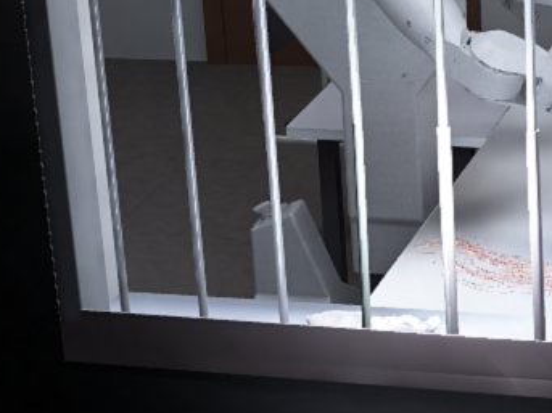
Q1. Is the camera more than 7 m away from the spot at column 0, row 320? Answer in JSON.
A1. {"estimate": false}

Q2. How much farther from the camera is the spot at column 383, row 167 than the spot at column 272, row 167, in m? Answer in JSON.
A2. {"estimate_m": 1.12}

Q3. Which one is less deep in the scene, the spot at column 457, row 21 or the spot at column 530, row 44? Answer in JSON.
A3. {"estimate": "spot at column 530, row 44"}

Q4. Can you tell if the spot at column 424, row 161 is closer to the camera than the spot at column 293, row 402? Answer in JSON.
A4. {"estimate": false}

